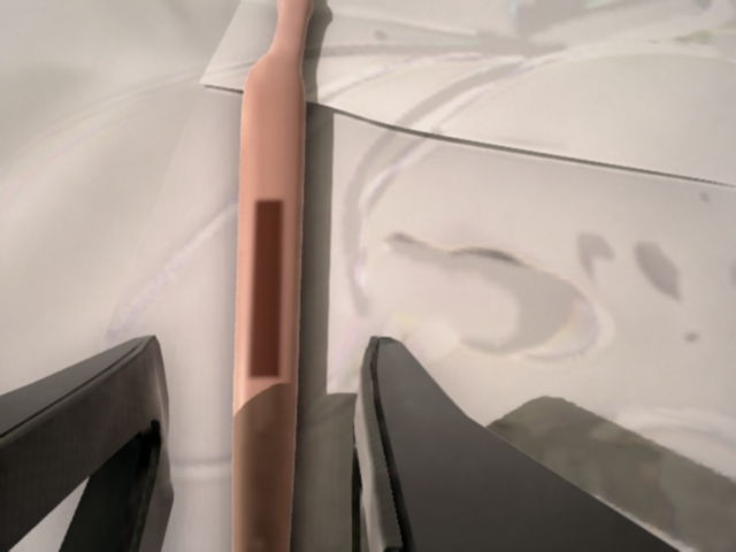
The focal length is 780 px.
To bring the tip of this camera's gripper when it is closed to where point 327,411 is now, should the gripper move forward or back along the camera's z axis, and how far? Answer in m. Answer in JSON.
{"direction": "forward", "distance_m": 0.018}

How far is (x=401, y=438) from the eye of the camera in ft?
0.212

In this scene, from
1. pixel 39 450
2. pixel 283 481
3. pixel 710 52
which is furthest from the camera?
pixel 710 52

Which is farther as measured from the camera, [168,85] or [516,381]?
[168,85]

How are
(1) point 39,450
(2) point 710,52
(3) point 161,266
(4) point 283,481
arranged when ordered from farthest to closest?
(2) point 710,52 > (3) point 161,266 > (4) point 283,481 > (1) point 39,450

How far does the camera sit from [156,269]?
135mm

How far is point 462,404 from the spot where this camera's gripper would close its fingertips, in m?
0.036

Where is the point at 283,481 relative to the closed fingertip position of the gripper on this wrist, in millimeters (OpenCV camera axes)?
(2, 16, 8)

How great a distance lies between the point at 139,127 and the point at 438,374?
0.074m

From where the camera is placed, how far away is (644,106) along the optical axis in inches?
5.95

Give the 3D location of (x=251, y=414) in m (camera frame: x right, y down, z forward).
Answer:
(-0.018, 0.021, 0.118)

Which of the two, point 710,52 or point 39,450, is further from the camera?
point 710,52

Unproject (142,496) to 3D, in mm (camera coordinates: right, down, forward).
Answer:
(-29, 28, 99)

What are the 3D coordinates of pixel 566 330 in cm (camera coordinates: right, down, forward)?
(3.3, 0.9, 13.1)

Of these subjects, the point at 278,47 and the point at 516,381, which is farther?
the point at 278,47

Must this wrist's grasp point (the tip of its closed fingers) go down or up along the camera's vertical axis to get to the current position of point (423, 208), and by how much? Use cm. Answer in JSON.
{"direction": "up", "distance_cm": 2.6}

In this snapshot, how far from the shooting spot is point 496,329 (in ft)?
0.429

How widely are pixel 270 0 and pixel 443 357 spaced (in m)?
0.084

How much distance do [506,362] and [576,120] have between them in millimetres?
52

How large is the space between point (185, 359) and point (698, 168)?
0.099 metres

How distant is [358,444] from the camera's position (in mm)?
85

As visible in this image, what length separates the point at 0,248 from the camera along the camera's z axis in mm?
136

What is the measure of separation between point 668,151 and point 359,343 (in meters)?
0.069

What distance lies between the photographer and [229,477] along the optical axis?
0.119 meters

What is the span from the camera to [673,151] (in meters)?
0.146

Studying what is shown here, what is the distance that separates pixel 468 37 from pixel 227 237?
6.5 cm

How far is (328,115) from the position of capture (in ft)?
0.491
